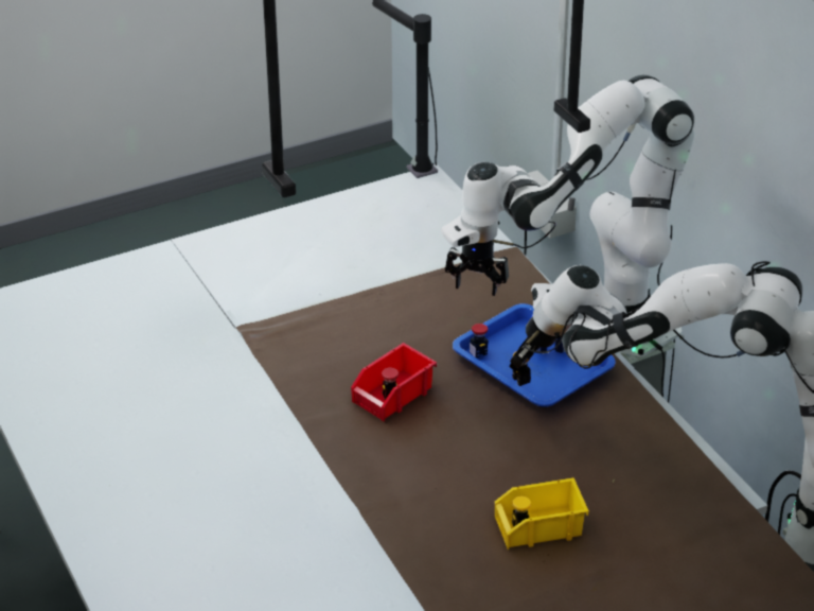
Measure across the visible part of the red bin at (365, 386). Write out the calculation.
Actual size: about 19.9 cm
Opposite edges: (359, 405), (429, 358)
Size in pixels = sqrt((429 - 359)^2 + (405 - 358)^2) = 84 px
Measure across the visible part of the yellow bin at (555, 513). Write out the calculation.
Actual size: about 20.3 cm
Opposite edges: (497, 521), (587, 506)
Size in pixels = sqrt((587 - 497)^2 + (521 - 506)^2) = 91 px
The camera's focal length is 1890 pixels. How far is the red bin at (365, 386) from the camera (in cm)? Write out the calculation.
Depth = focal length * actual size / size in pixels = 1890 * 19.9 / 84 = 447.8 cm
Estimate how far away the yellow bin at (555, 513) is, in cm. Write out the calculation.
Depth = focal length * actual size / size in pixels = 1890 * 20.3 / 91 = 421.6 cm
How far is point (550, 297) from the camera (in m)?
4.132
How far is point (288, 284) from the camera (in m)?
4.848
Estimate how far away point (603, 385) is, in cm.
451.3
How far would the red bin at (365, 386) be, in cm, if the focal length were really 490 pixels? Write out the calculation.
Depth = focal length * actual size / size in pixels = 490 * 19.9 / 84 = 116.1 cm
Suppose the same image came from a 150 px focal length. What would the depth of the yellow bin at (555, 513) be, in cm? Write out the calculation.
Depth = focal length * actual size / size in pixels = 150 * 20.3 / 91 = 33.5 cm
